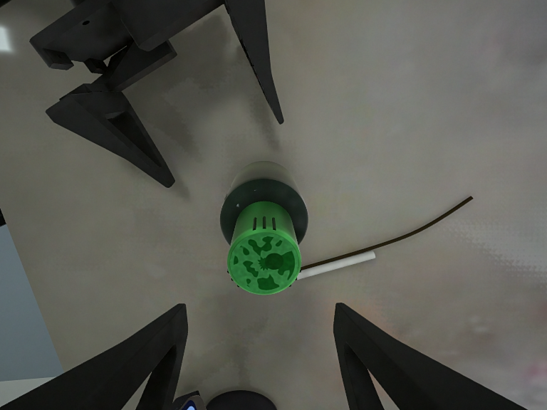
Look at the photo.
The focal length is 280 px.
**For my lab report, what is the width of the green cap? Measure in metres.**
0.033 m

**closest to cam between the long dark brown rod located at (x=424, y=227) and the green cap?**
the green cap

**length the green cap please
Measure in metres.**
0.054 m

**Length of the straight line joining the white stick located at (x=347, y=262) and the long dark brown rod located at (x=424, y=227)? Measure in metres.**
0.083 m

